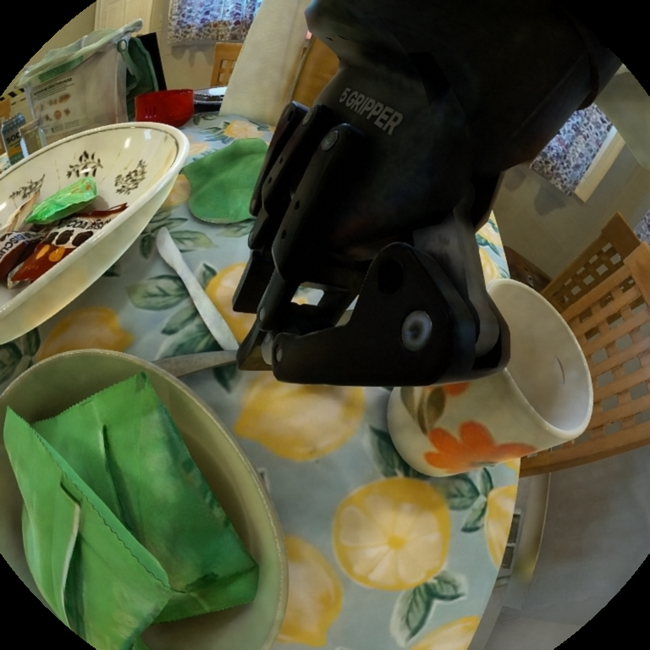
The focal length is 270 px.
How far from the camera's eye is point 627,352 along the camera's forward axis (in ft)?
0.944

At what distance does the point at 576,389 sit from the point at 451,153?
140 millimetres

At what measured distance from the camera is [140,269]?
0.606 ft

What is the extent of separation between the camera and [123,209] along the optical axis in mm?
163

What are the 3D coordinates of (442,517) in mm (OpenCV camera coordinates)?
(74, 122, 132)

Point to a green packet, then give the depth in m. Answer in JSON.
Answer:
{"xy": [66, 487], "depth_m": 0.040}

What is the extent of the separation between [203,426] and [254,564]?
0.059 metres

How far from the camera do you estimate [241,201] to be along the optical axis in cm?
25.1

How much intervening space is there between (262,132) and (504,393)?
0.511 meters

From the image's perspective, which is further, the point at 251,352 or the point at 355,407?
the point at 355,407

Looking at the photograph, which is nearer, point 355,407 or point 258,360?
point 258,360

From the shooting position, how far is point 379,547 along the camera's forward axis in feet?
0.385

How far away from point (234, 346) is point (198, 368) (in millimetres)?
31

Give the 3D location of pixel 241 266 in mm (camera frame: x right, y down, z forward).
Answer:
(-67, -47, 210)

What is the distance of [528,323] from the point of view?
12.9 cm

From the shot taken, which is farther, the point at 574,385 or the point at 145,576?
the point at 574,385

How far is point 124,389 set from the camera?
2.96 inches

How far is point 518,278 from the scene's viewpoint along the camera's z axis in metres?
0.905
